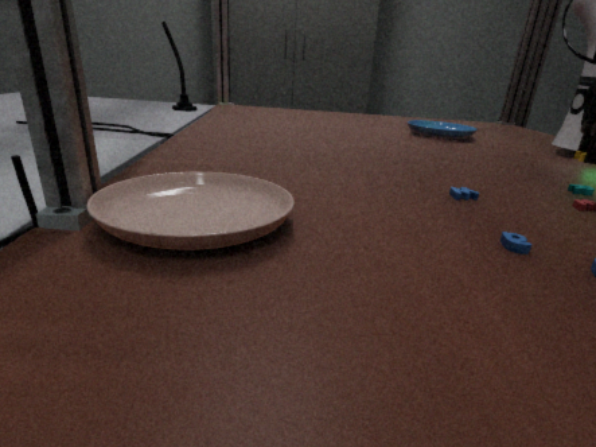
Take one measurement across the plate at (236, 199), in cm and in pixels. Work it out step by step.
Real size ~ 18.9 cm
Opposite edges: (89, 211), (290, 211)
Apparent size = 290 - 89 = 201 px
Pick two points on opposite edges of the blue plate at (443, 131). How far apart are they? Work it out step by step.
Real size ~ 18.1 cm
Opposite edges: (407, 125), (473, 133)
Apparent size = sqrt((473 - 407)**2 + (133 - 125)**2) = 66 px
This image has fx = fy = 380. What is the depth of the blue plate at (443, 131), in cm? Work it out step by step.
Depth = focal length * real size / apparent size = 380 * 18.1 / 66 = 104.2 cm
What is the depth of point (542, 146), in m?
1.104
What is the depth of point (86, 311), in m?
0.254
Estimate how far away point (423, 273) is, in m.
0.337
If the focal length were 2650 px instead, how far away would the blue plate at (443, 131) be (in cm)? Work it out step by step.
Depth = focal length * real size / apparent size = 2650 * 18.1 / 66 = 726.7 cm
